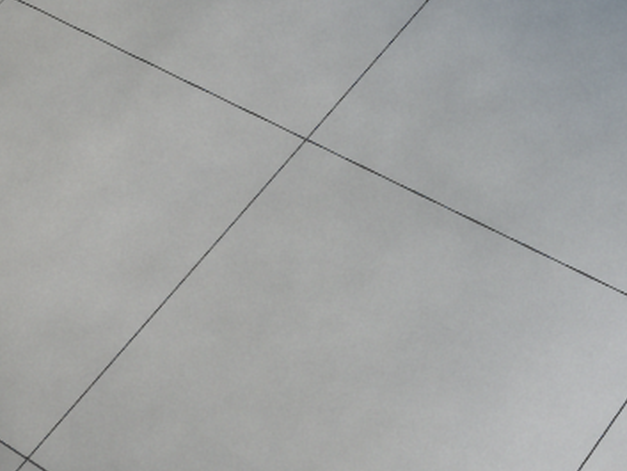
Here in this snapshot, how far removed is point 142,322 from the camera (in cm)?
224.6

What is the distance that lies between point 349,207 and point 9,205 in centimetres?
49.3

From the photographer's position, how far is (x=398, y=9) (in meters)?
2.508

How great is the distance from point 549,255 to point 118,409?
597 mm

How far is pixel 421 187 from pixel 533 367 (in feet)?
1.076

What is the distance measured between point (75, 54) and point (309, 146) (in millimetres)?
429

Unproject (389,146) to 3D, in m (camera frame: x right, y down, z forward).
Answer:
(0.107, -0.125, 2.356)

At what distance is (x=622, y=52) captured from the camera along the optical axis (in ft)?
7.837

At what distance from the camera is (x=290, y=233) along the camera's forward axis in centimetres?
229.4

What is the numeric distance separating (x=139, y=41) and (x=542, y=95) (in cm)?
62.5

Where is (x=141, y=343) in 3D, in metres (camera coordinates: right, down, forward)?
(-0.228, 0.143, 2.227)

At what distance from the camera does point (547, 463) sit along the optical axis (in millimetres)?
2028

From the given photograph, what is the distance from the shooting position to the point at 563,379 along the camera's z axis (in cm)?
209.2

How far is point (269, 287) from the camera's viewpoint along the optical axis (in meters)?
2.247

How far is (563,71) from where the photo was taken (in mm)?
2385

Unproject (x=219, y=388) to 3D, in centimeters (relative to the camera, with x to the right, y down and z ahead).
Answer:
(-12.1, 19.7, 216.6)

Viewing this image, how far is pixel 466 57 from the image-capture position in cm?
243.0
